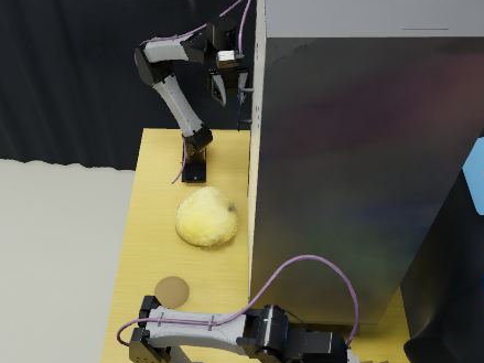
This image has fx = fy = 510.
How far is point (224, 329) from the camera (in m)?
0.853
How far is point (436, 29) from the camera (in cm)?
63.6
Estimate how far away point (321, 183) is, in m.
0.855
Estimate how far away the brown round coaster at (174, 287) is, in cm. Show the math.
Physical size ≈ 9.9 cm
Opposite edges: (160, 280), (183, 303)
Apparent size = √((183 − 160)² + (303 − 280)²) = 33 px
Distance from the camera = focal length × physical size / apparent size = 510 × 9.9 / 33 = 153.0 cm
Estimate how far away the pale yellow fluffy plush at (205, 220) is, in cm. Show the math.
Physical size ≈ 19.7 cm
Opposite edges: (183, 241), (231, 198)
Apparent size = √((231 − 183)² + (241 − 198)²) = 64 px
Distance from the camera = focal length × physical size / apparent size = 510 × 19.7 / 64 = 157.0 cm
